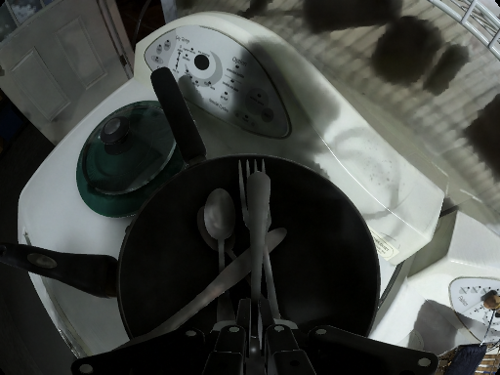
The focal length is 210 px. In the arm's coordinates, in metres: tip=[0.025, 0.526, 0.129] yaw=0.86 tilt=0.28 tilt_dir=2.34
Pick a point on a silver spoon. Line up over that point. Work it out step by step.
Silver spoon: pixel (213, 218)
Where the gripper would land: (252, 303)
Error right in the picture ~ -0.035 m
Error up in the picture ~ 0.076 m
Picture right, in the arm's axes = (cos(yaw), sin(yaw)) = (cos(0.86), sin(0.86)) = (0.652, 0.758)
Picture up, in the arm's axes = (-sin(yaw), cos(yaw)) = (-0.758, 0.652)
Move = error right * picture right + error up * picture up = -0.035 * (0.652, 0.758) + 0.076 * (-0.758, 0.652) = (-0.080, 0.023) m
New position = tip + move = (0.025, 0.526) + (-0.080, 0.023) = (-0.055, 0.549) m
Distance to move = sqrt((-0.080)**2 + 0.023**2) = 0.083 m
Lined up to begin with (within 0.02 m)? 0.083 >= 0.02, so no
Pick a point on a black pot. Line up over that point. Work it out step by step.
Black pot: pixel (171, 107)
Where the gripper would land: (252, 303)
Error right in the picture ~ -0.089 m
Error up in the picture ~ 0.190 m
Picture right, in the arm's axes = (cos(yaw), sin(yaw)) = (cos(0.86), sin(0.86)) = (0.652, 0.758)
Picture up, in the arm's axes = (-sin(yaw), cos(yaw)) = (-0.758, 0.652)
Move = error right * picture right + error up * picture up = -0.089 * (0.652, 0.758) + 0.190 * (-0.758, 0.652) = (-0.202, 0.056) m
New position = tip + move = (0.025, 0.526) + (-0.202, 0.056) = (-0.177, 0.582) m
Distance to move = sqrt((-0.202)**2 + 0.056**2) = 0.210 m
Lined up to begin with (within 0.02 m)? 0.210 >= 0.02, so no
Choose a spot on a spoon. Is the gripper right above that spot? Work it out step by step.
Spoon: pixel (212, 241)
Where the gripper would land: (252, 303)
Error right in the picture ~ -0.035 m
Error up in the picture ~ 0.054 m
Picture right, in the arm's axes = (cos(yaw), sin(yaw)) = (cos(0.86), sin(0.86)) = (0.652, 0.758)
Picture up, in the arm's axes = (-sin(yaw), cos(yaw)) = (-0.758, 0.652)
Move = error right * picture right + error up * picture up = -0.035 * (0.652, 0.758) + 0.054 * (-0.758, 0.652) = (-0.064, 0.009) m
New position = tip + move = (0.025, 0.526) + (-0.064, 0.009) = (-0.039, 0.535) m
Distance to move = sqrt((-0.064)**2 + 0.009**2) = 0.065 m
Lined up (within 0.02 m)? 0.065 >= 0.02, so no
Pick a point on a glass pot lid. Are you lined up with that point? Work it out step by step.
Glass pot lid: pixel (138, 137)
Where the gripper would land: (252, 303)
Error right in the picture ~ -0.175 m
Error up in the picture ~ 0.214 m
Picture right, in the arm's axes = (cos(yaw), sin(yaw)) = (cos(0.86), sin(0.86)) = (0.652, 0.758)
Picture up, in the arm's axes = (-sin(yaw), cos(yaw)) = (-0.758, 0.652)
Move = error right * picture right + error up * picture up = -0.175 * (0.652, 0.758) + 0.214 * (-0.758, 0.652) = (-0.276, 0.007) m
New position = tip + move = (0.025, 0.526) + (-0.276, 0.007) = (-0.251, 0.533) m
Distance to move = sqrt((-0.276)**2 + 0.007**2) = 0.276 m
Lined up (within 0.02 m)? 0.276 >= 0.02, so no
